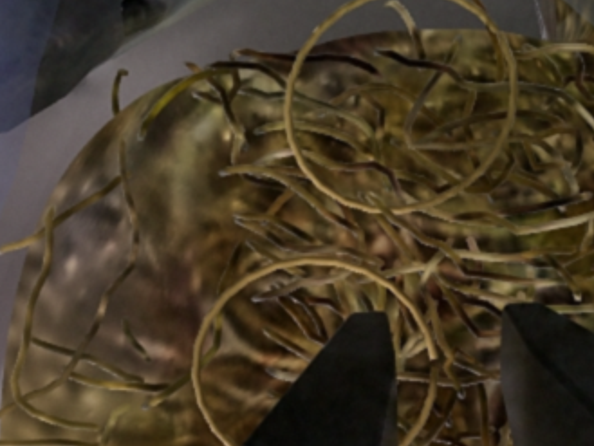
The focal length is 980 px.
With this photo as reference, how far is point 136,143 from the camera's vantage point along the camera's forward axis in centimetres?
13.7

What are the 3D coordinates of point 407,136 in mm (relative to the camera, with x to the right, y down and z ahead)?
(14, -11, 126)

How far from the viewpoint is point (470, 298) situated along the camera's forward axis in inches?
4.96

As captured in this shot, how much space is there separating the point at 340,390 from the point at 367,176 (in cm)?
5.2

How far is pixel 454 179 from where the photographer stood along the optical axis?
0.410 ft

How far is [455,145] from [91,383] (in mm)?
57

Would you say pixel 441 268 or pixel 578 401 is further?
pixel 441 268

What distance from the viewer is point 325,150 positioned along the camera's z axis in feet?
0.43

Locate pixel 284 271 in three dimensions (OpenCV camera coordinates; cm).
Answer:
(-0.2, 0.7, 13.2)

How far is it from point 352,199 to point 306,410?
4.9 centimetres

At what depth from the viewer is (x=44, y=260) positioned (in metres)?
0.14

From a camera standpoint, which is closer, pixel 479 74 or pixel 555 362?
pixel 555 362

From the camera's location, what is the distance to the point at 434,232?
0.13 m

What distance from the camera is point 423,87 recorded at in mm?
132

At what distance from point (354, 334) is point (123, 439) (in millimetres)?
50

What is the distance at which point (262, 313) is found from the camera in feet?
0.43
